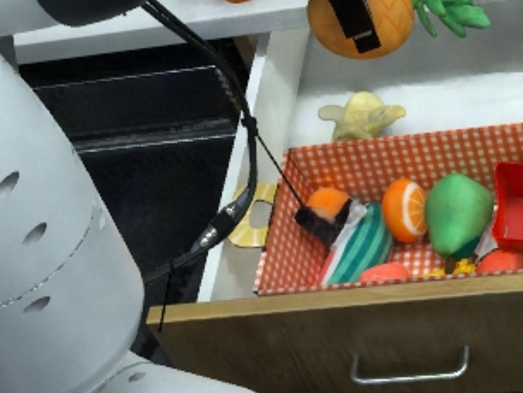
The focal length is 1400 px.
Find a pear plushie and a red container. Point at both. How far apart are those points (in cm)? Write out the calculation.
Pear plushie: at (451, 202), depth ≈ 132.9 cm
Red container: at (510, 204), depth ≈ 134.7 cm
Gap in the image plane ≈ 5.7 cm
Depth gap = 134.7 - 132.9 = 1.8 cm
Distance = √(gap in the image plane² + depth gap²) = √(5.7² + 1.8²) = 6.0 cm
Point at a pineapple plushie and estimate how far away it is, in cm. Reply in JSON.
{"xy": [399, 18], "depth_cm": 125.0}
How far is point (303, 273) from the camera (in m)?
1.353
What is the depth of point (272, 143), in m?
1.499
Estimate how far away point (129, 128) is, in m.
1.598
